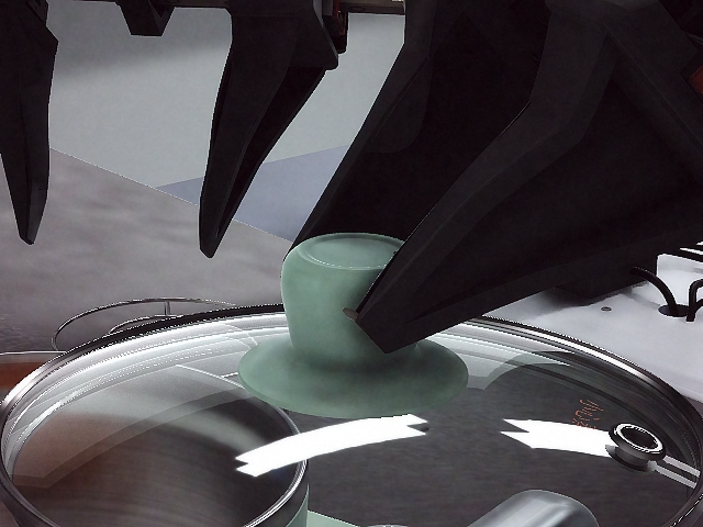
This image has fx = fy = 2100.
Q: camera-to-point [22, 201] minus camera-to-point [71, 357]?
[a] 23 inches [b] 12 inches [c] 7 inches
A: c
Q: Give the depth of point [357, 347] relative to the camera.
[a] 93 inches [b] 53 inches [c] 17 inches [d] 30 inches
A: c
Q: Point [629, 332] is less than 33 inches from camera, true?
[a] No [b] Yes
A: a
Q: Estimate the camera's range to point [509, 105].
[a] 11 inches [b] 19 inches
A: b
